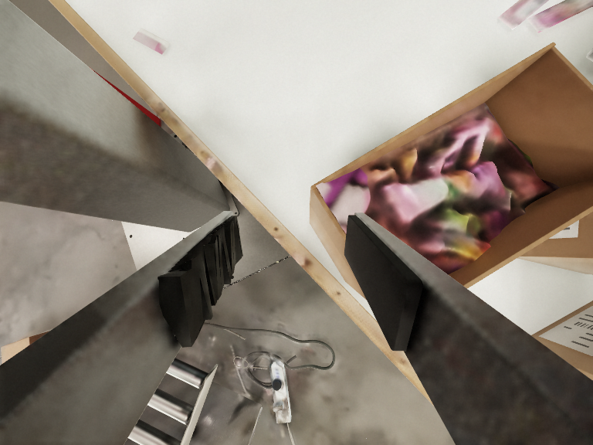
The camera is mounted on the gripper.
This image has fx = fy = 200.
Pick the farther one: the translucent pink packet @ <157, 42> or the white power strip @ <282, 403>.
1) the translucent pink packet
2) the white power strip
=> 2
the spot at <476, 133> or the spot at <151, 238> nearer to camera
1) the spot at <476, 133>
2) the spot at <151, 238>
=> 1
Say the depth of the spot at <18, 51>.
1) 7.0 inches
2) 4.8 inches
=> 1
